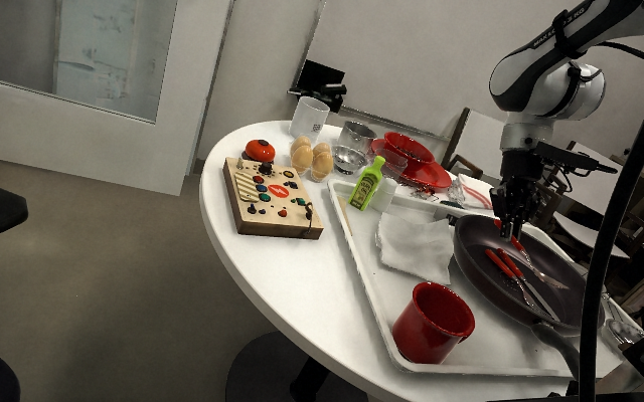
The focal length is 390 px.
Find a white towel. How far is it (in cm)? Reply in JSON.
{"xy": [432, 254], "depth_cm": 72.2}
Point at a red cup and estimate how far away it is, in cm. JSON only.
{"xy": [426, 338], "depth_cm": 50.6}
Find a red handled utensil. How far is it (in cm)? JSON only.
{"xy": [541, 277], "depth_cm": 69.6}
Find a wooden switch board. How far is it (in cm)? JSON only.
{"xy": [267, 199], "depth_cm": 67.8}
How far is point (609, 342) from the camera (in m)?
0.751
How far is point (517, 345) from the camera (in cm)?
65.0
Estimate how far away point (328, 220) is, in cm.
75.5
